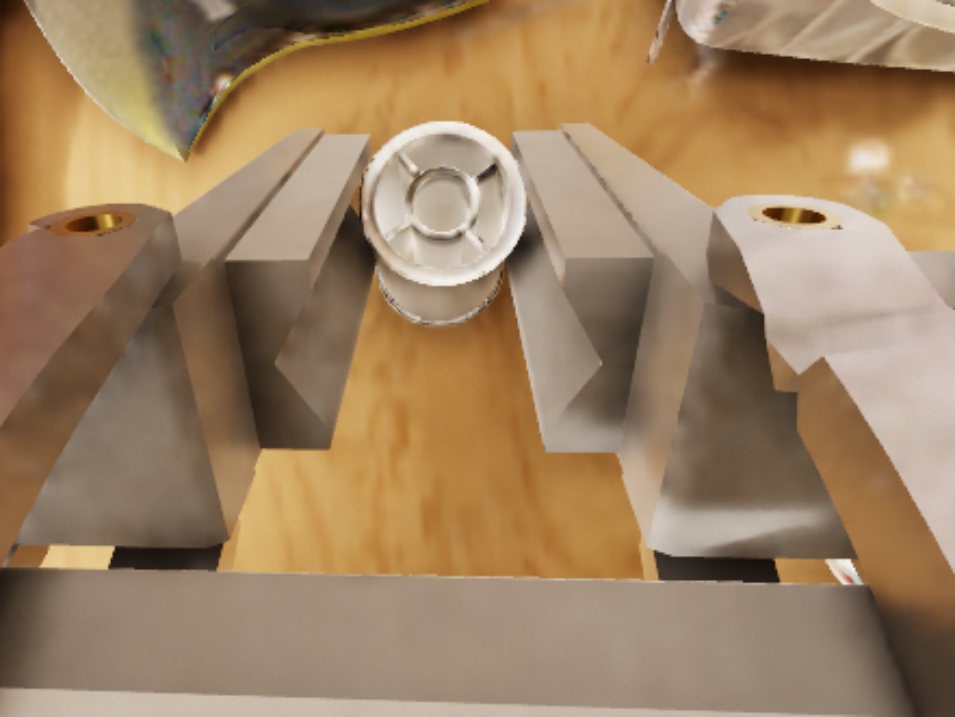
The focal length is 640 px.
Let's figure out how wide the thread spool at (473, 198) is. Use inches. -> About 0.9 in.
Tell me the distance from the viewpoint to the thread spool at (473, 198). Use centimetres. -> About 9.3 cm.
